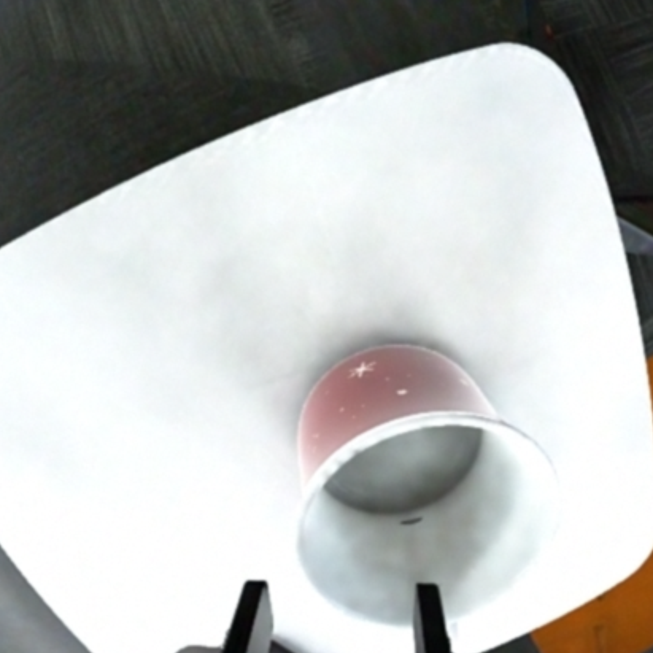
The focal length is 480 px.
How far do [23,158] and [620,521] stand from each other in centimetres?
105.5

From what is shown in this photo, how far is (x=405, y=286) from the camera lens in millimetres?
218

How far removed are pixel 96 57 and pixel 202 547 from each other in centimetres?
88.4

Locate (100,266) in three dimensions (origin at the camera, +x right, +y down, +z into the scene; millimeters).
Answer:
(-108, -26, 213)

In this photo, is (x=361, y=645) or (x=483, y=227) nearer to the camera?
(x=483, y=227)

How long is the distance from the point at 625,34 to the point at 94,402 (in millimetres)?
1125

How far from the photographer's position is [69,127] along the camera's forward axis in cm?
78.1

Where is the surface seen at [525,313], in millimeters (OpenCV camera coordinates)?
(97, -5, 223)

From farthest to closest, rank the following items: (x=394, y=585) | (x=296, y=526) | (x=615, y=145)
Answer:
(x=615, y=145) → (x=394, y=585) → (x=296, y=526)

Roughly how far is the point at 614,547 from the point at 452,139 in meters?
0.28

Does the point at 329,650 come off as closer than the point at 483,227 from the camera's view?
No

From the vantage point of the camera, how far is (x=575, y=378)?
9.12 inches

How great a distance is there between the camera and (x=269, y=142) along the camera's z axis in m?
0.20

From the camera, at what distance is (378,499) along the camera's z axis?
0.768ft

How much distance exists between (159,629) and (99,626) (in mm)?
46

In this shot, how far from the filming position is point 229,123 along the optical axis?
79.0cm

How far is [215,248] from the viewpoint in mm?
212

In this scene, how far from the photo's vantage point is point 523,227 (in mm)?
213

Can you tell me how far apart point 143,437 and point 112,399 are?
0.081ft

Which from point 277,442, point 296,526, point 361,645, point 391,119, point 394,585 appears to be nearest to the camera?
point 296,526

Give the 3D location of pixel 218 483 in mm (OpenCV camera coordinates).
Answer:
(-56, 82, 239)

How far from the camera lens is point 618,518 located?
10.08 inches

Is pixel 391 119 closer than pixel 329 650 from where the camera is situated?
Yes
